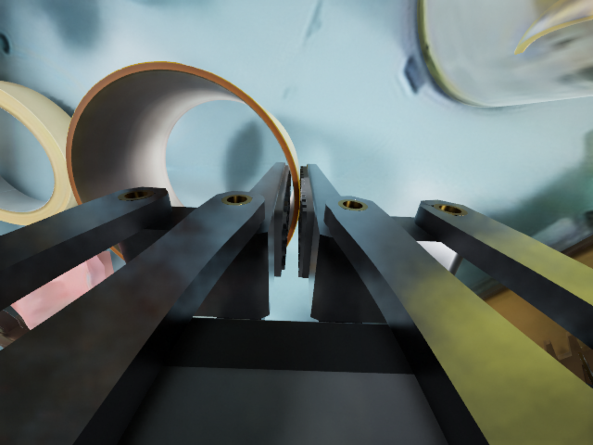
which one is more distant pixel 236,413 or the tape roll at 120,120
The tape roll at 120,120.
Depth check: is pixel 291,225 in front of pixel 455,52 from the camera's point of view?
Yes.
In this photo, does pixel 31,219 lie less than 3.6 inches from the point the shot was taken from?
No.
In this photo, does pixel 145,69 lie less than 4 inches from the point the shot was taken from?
Yes.
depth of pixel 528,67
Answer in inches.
3.6 inches.
